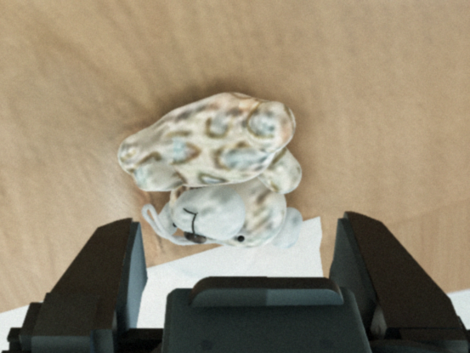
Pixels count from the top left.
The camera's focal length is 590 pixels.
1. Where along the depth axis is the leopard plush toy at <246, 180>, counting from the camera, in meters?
0.205 meters
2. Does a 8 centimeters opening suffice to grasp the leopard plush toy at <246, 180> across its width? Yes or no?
yes
